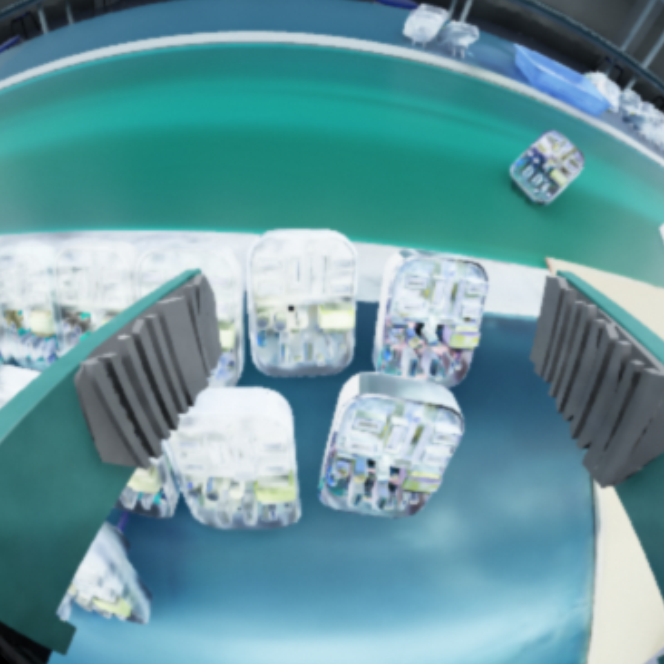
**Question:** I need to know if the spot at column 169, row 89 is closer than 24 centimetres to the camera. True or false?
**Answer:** False

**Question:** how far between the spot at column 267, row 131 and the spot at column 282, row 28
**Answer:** Best guess: 35.6 centimetres.

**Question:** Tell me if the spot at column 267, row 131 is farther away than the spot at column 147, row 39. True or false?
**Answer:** False

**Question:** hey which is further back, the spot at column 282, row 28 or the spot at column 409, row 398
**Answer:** The spot at column 282, row 28.

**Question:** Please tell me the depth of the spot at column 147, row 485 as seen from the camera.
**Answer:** Close to 13.9 centimetres.

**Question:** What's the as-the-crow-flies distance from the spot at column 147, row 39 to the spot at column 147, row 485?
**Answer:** Just about 71.8 centimetres.

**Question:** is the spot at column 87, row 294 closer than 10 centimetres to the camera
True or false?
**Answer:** False

